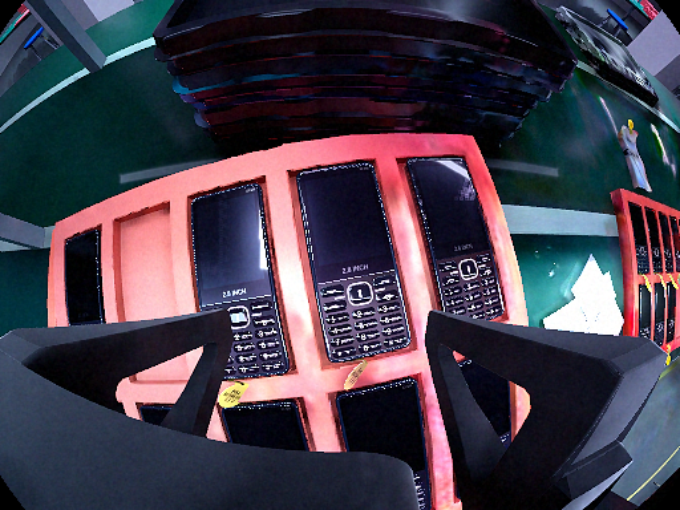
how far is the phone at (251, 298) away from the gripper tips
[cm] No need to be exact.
9

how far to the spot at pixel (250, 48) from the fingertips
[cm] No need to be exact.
22

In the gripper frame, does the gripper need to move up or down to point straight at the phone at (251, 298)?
down

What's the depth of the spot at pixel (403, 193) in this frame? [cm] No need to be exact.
18

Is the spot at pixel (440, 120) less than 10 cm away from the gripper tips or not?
no

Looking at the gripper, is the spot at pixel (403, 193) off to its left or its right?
right

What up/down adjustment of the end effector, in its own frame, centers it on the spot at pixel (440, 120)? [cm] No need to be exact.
12 up

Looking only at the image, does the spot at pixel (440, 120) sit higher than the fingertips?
yes

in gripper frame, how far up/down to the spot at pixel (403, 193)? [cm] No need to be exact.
4 up

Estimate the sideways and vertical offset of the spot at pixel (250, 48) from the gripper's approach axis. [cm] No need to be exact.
7 left and 16 up

